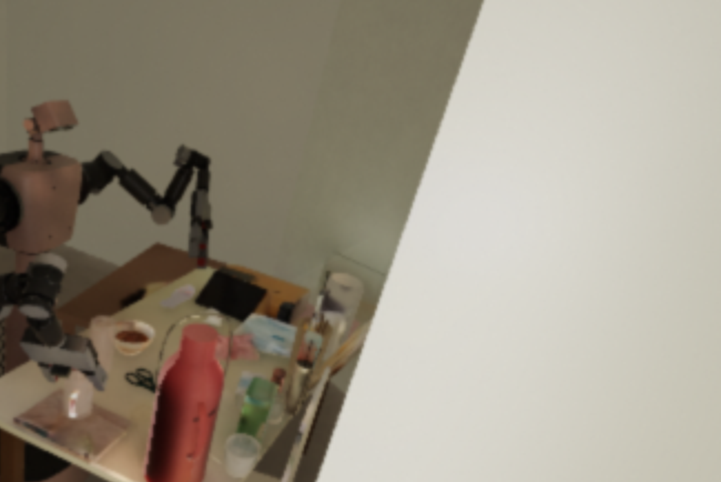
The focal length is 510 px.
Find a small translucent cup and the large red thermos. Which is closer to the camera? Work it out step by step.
Small translucent cup: pixel (240, 463), depth ≈ 129.9 cm
Large red thermos: pixel (187, 420), depth ≈ 114.6 cm
Comparison: 114.6 < 129.9
Answer: large red thermos
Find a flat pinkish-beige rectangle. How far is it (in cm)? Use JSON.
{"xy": [49, 418], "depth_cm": 134.7}
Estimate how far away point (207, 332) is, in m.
1.142
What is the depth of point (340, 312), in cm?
189.1
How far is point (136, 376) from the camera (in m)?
1.598
